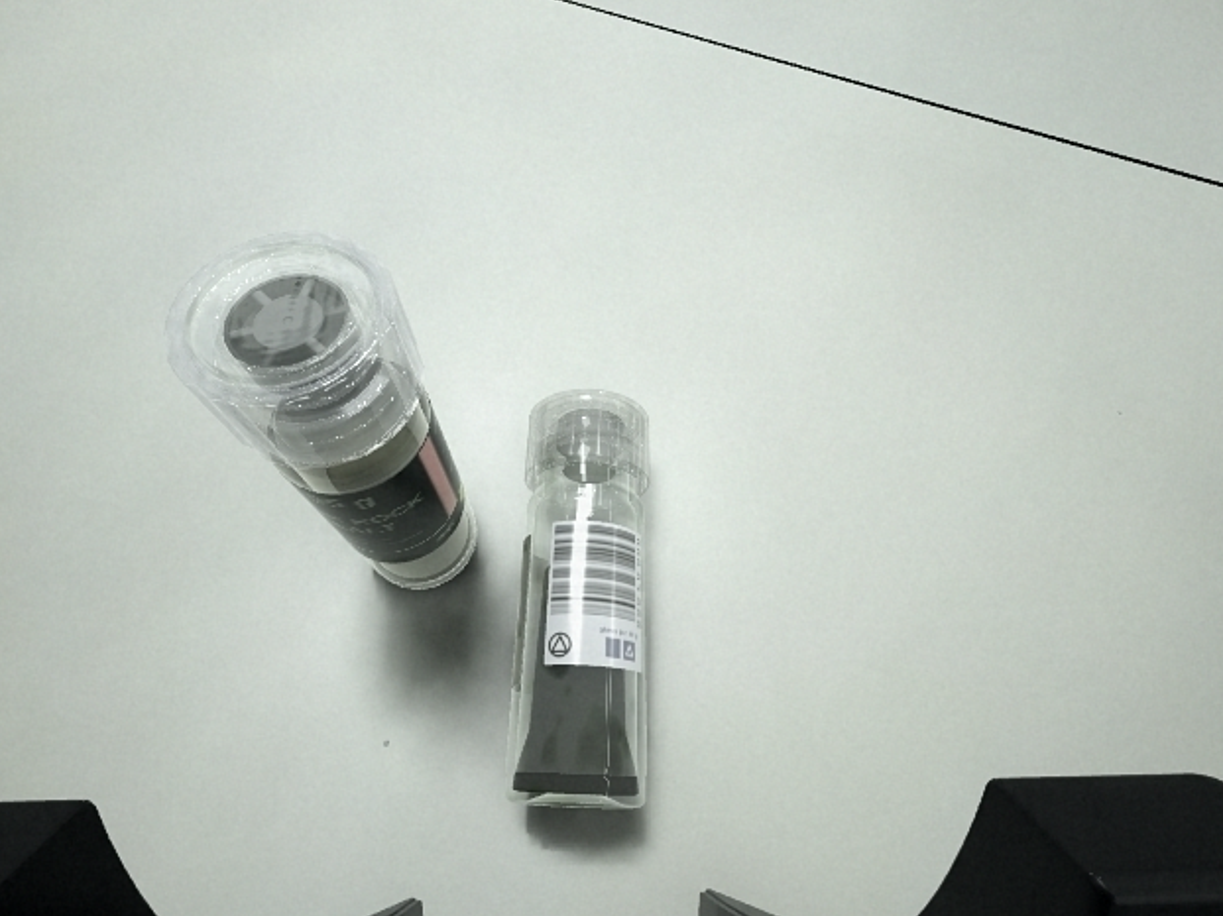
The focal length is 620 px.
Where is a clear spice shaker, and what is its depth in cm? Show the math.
Location: (575, 441)
Edge pixels: (575, 807), (581, 389)
Size in the image = √((581 - 575)² + (807 - 389)²) = 418 px
Real size ≈ 13.1 cm
Depth = focal length × real size / size in the image = 620 × 13.1 / 418 = 19.4 cm
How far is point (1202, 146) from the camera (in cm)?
35.8
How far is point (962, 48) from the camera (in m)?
0.40
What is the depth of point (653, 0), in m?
0.43
